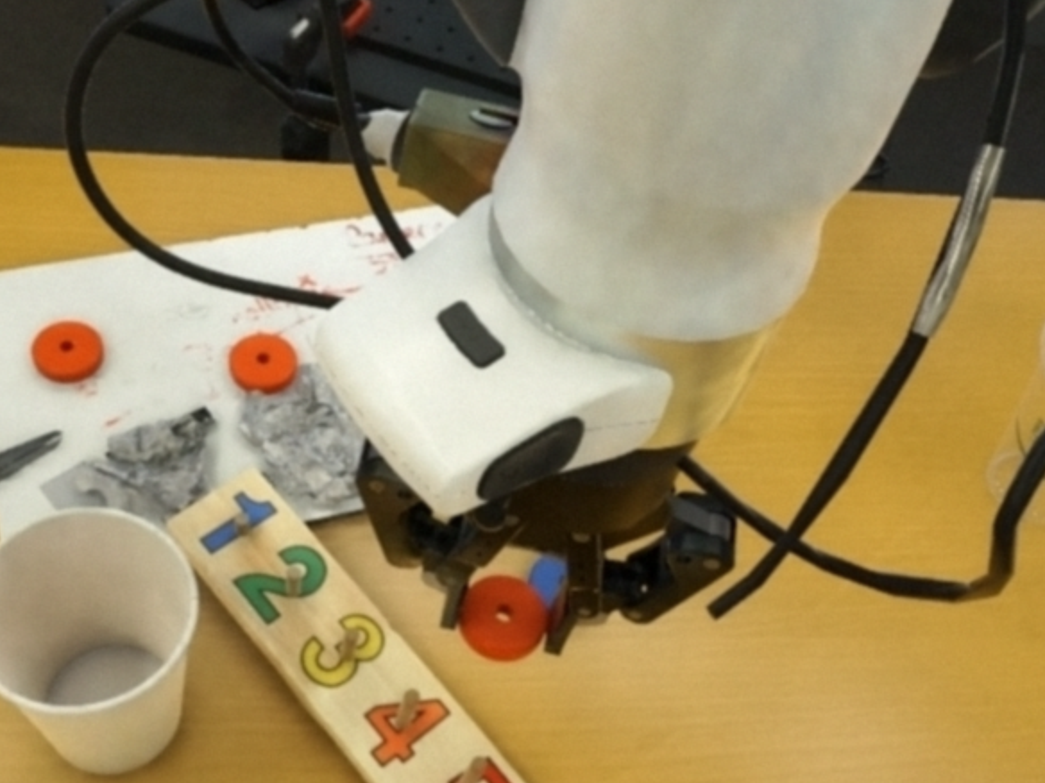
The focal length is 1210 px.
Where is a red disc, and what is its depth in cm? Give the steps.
Position in the image: (489, 596)
Edge pixels: (502, 576), (502, 661)
Span in the image = 661 − 576 = 85 px
Actual span ≈ 3.7 cm
Depth = focal length × actual span ÷ span in the image = 1210 × 3.7 ÷ 85 = 52.7 cm
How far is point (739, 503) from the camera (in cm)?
35.2
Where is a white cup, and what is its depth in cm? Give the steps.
Position in the image: (70, 644)
Edge pixels: (2, 538), (180, 708)
Span in the image = √((180 − 2)² + (708 − 538)²) = 246 px
Actual span ≈ 10.4 cm
Depth = focal length × actual span ÷ span in the image = 1210 × 10.4 ÷ 246 = 51.2 cm
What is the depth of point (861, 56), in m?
0.237
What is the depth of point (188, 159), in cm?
76.1
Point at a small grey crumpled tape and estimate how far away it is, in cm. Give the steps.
Position in the image: (163, 485)
Edge pixels: (74, 486), (205, 457)
Span in the image = √((205 − 74)² + (486 − 457)²) = 134 px
Actual span ≈ 6.5 cm
Depth = focal length × actual span ÷ span in the image = 1210 × 6.5 ÷ 134 = 58.7 cm
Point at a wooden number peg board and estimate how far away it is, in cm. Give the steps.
Position in the image: (374, 694)
Edge pixels: (303, 706), (393, 632)
Span in the image = √((393 − 303)² + (706 − 632)²) = 117 px
Actual span ≈ 5.4 cm
Depth = focal length × actual span ÷ span in the image = 1210 × 5.4 ÷ 117 = 55.8 cm
